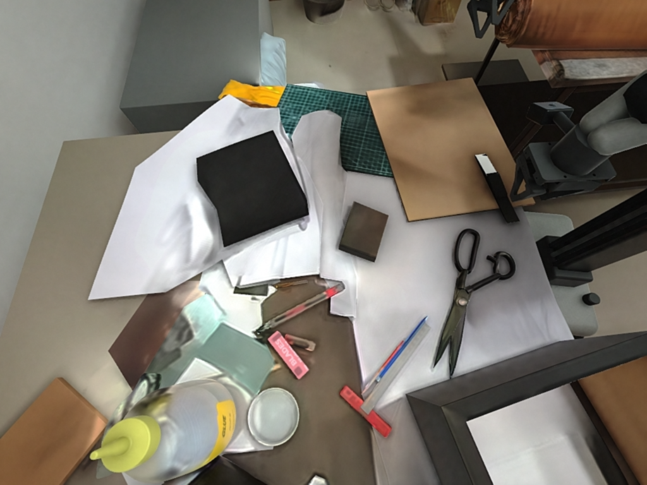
Estimate, in the real 3D scene, the distance from the black strip at 487,167 to the brown panel at 416,118. Measure in centimetres.
about 18.5 centimetres
Of the black framed box at 603,395 and the brown panel at 416,118, which has the smaller depth?
the black framed box
Please report the distance between the lens and the point at 575,17. Measure in centimetres.
about 63.8 centimetres
